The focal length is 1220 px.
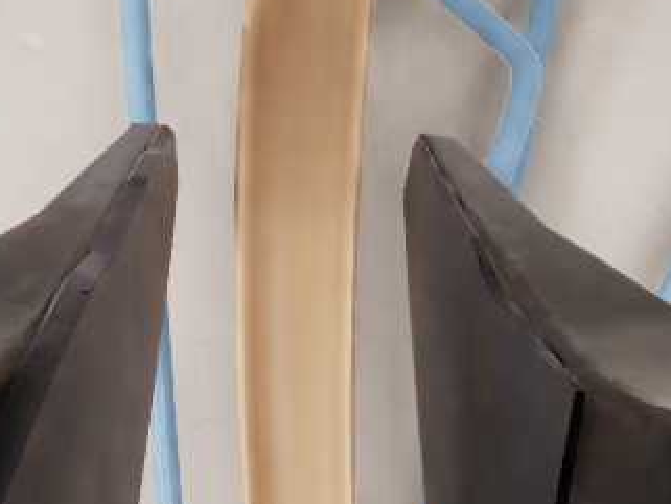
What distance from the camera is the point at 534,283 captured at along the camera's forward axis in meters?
0.096

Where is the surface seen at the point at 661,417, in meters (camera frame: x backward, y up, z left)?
(-0.064, -0.008, -0.017)

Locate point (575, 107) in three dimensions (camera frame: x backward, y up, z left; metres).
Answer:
(-0.179, 0.021, -0.035)

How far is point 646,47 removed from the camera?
0.176 metres

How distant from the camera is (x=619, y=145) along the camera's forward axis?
180 mm

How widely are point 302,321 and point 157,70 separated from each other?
2.03 inches

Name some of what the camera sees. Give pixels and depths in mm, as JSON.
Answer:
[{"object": "beige hanger", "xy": [295, 327], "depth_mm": 158}]

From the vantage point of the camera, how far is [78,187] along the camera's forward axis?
116 millimetres

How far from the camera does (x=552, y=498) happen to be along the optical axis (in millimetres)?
82

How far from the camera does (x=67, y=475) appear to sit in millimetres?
86

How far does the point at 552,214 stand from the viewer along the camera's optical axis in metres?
0.183

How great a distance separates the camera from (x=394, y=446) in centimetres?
19.4
